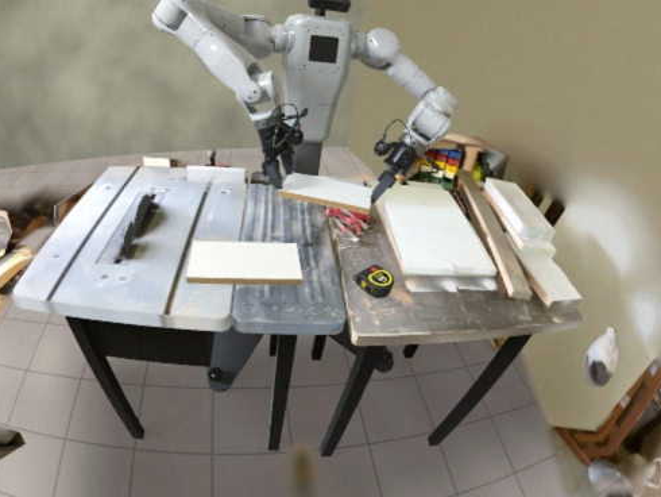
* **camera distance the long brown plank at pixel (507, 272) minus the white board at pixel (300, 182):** -15.1 cm
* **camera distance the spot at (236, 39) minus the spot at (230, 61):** 14.8 cm
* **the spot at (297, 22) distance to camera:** 90.5 cm
